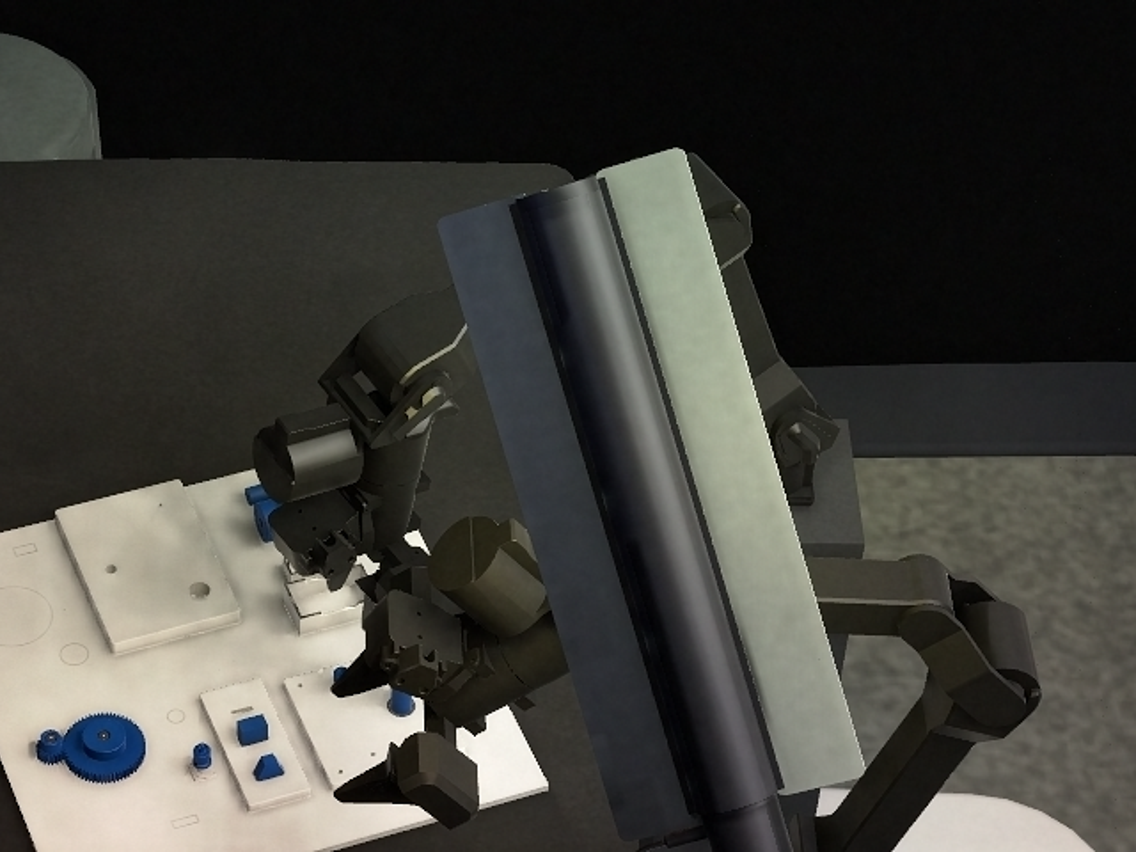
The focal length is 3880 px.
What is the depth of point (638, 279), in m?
2.170
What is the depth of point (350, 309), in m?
3.296
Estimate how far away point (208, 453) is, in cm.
317.2
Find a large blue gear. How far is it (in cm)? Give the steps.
Pixel: (84, 748)
Edges: (66, 748), (145, 748)
Span in pixels = 145 - 66 = 79 px
True span: about 6.0 cm
Depth = focal length * true span / span in pixels = 3880 * 6.0 / 79 = 294.7 cm
